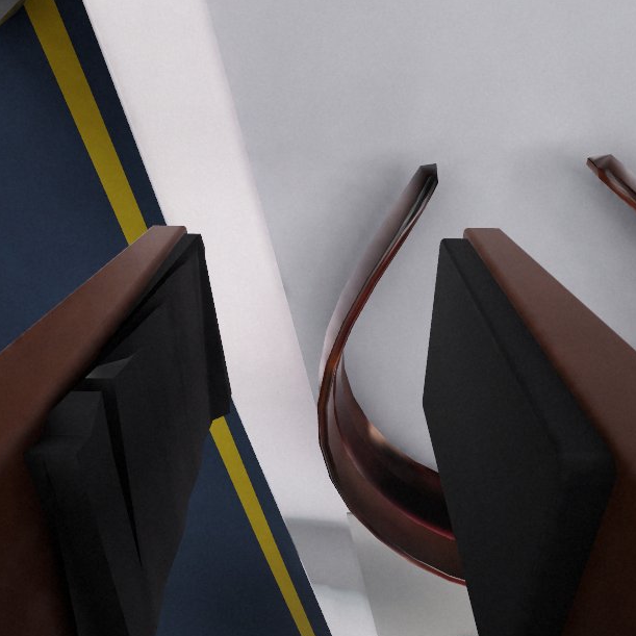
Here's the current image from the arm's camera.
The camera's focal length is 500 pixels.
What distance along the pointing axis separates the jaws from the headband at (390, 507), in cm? 7.4 centimeters
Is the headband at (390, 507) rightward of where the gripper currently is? yep
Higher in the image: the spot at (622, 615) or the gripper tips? the gripper tips
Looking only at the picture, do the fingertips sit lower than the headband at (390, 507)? nope
